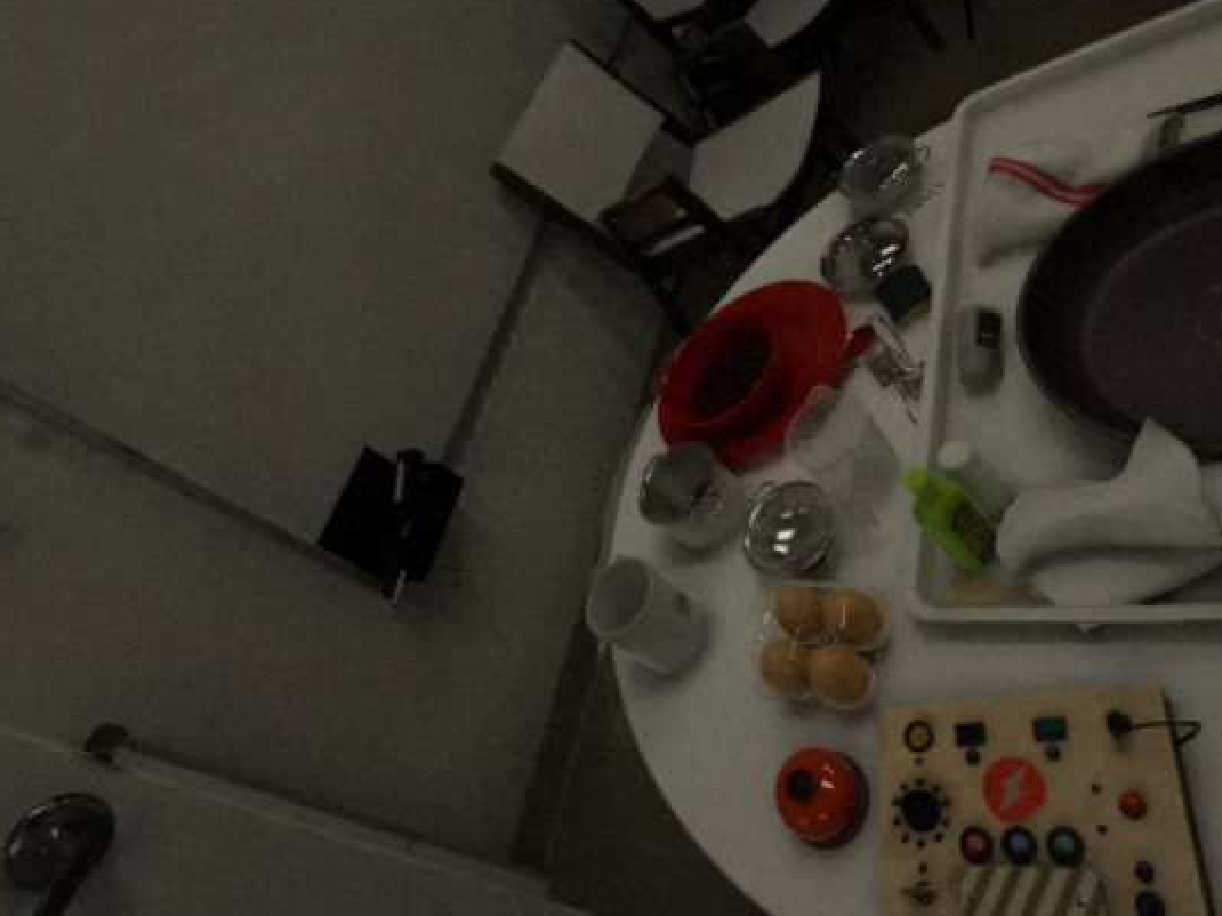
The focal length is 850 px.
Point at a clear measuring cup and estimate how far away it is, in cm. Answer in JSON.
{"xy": [832, 428], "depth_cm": 82.2}
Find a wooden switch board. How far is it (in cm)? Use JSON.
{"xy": [987, 830], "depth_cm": 55.8}
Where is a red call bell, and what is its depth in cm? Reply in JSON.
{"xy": [814, 805], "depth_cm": 62.9}
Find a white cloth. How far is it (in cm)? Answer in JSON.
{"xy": [1058, 531], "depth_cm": 61.1}
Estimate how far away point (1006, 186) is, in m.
0.835
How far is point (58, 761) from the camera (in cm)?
85.1
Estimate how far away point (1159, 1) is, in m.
2.035
